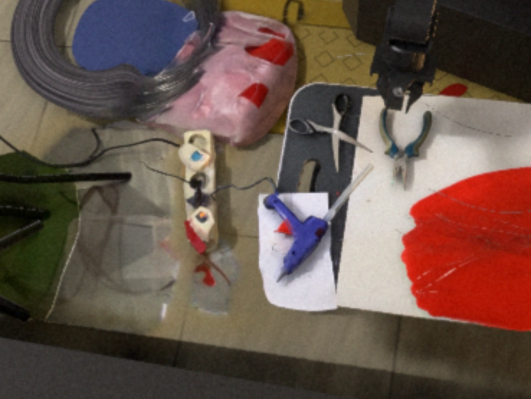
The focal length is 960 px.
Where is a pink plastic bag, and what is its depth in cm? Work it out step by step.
Location: (253, 48)
Opposite edges: (195, 61), (274, 122)
Apparent size = √((274 − 195)² + (122 − 61)²) = 100 px
Actual size ≈ 21.6 cm
Depth = focal length × actual size / apparent size = 960 × 21.6 / 100 = 207.4 cm
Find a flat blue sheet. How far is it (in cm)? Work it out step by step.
Location: (146, 45)
Opposite edges: (76, 28), (188, 41)
Apparent size = √((188 − 76)² + (41 − 28)²) = 113 px
Actual size ≈ 25.3 cm
Depth = focal length × actual size / apparent size = 960 × 25.3 / 113 = 214.9 cm
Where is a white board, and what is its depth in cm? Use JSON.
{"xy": [383, 290], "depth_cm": 154.1}
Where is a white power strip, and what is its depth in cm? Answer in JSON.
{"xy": [202, 212], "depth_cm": 184.7}
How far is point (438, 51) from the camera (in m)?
1.92
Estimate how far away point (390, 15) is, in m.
1.46
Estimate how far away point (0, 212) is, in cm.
187.5
